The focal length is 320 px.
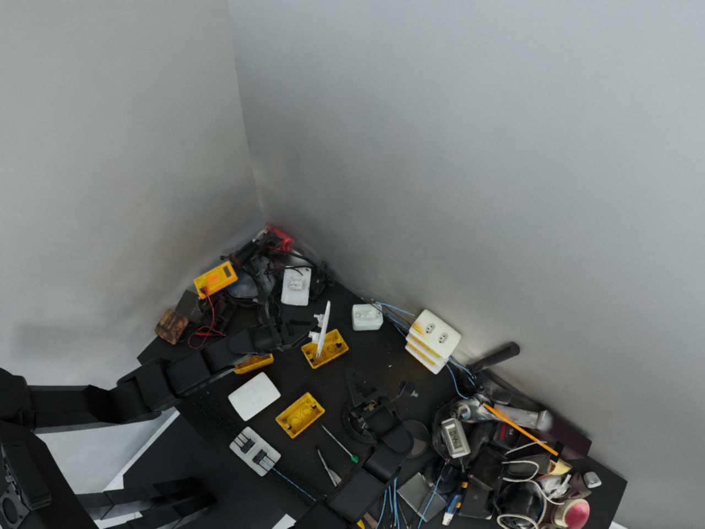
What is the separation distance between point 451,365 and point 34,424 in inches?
40.31

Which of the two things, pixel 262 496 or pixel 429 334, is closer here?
pixel 429 334

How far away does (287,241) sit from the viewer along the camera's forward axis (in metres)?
0.982

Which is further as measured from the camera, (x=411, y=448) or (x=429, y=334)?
(x=429, y=334)

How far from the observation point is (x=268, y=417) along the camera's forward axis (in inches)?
29.40

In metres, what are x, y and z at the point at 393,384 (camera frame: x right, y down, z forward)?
(0.112, 0.328, 0.823)

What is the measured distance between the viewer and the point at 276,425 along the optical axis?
737 mm

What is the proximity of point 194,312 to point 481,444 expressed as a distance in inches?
34.58

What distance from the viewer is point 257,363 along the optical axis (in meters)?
0.758

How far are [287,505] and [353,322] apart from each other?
1.753ft

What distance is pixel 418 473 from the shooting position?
68.4cm

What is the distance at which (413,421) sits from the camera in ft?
2.505

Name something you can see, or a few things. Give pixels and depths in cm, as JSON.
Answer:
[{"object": "digital clock", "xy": [457, 449], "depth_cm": 68.4}, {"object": "white switch plate", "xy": [318, 339], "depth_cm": 66.1}]

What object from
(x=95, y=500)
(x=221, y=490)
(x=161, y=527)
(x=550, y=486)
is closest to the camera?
(x=95, y=500)

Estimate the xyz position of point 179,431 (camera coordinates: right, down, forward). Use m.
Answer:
(-0.730, 0.704, 1.072)

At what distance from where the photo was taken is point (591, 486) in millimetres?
607

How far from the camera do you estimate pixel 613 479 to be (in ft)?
2.116

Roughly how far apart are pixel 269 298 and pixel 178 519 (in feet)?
2.472
